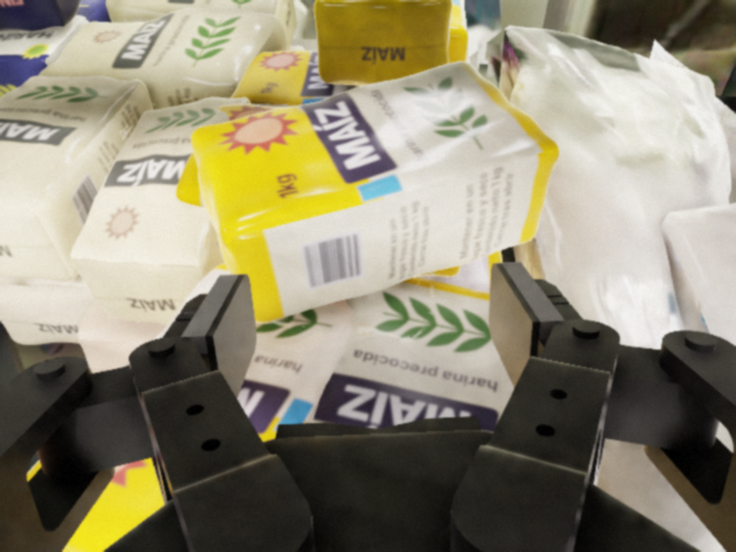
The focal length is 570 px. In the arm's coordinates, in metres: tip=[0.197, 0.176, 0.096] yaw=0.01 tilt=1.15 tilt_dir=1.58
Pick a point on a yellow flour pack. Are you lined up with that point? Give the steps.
Yellow flour pack: pixel (444, 154)
Spot straight below the gripper: (378, 473)
Gap right in the image: about 0.037 m
Gap up in the image: about 0.122 m
Image right, in the arm's axes = (cos(yaw), sin(yaw)) = (cos(0.01), sin(0.01)) = (1.000, 0.010)
Image up, in the arm's axes = (-sin(yaw), cos(yaw)) = (-0.010, 1.000)
Move = gap right * image right + gap up * image up = 0.037 * (1.000, 0.010) + 0.122 * (-0.010, 1.000) = (0.036, 0.122) m
Goal = tip + move = (0.197, 0.176) + (0.036, 0.122) = (0.233, 0.298) m
Distance to move = sqrt(0.036^2 + 0.122^2) = 0.127 m
Lined up (within 0.02 m)? 0.127 >= 0.02, so no
